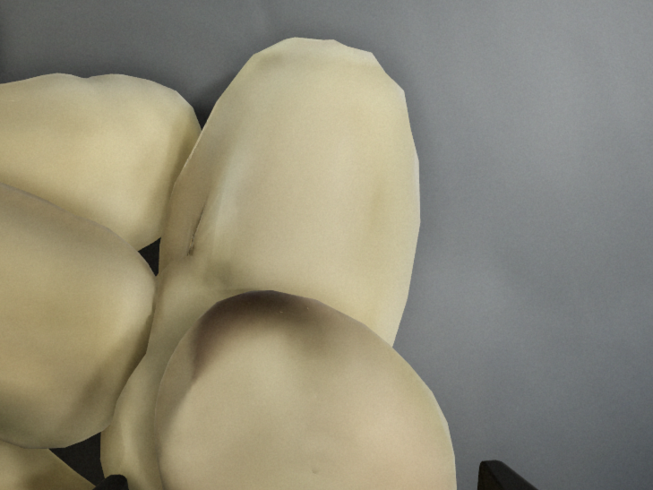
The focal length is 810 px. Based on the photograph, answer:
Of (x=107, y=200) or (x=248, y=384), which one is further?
(x=107, y=200)

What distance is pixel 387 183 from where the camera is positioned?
102 mm

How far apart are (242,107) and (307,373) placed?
0.152ft

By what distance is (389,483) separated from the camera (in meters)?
0.083

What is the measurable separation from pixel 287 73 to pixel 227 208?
21 mm

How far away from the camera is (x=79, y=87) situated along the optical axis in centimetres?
12.6

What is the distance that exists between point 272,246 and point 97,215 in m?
0.037

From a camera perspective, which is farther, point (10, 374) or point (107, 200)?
point (107, 200)

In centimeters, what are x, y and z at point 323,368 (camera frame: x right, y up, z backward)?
(0.0, -1.2, -8.1)

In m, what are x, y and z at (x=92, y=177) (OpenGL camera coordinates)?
(-0.034, 0.010, -0.120)

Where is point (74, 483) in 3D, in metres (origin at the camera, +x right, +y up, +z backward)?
(-0.037, -0.035, -0.120)

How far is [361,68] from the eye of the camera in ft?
0.361

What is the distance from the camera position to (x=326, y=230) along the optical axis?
0.097 m

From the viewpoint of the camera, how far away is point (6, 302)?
9.9 cm

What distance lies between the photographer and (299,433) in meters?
0.079

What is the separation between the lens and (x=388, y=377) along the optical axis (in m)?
0.086

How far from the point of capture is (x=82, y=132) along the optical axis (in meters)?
0.120

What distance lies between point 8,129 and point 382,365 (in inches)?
2.69

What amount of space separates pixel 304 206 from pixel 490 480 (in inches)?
1.73

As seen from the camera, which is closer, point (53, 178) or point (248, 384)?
point (248, 384)

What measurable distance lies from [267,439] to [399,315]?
1.26 inches
